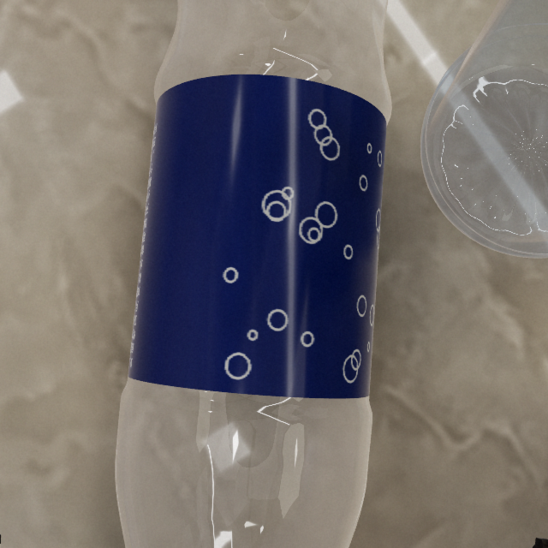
> Give the depth of point (383, 396) relative to the camera.
18.4 centimetres.
> So how far away from us is point (205, 90) in this picture?
13.6 centimetres.
> When you look at this picture and think about how far things are from the camera, which would you say is nearer, point (98, 104) or point (202, 123)?
Point (202, 123).
> Would you say point (118, 152) sits under 10 centimetres away from the camera? Return a boolean.
False
> How far is point (383, 396) to point (118, 152)?
10.9 centimetres.
> Find the real distance, not the image one, between point (108, 422) and point (27, 468).
2.7 centimetres.
> Let me know whether point (108, 422) is farther from the camera than 8 centimetres. Return a boolean.
True
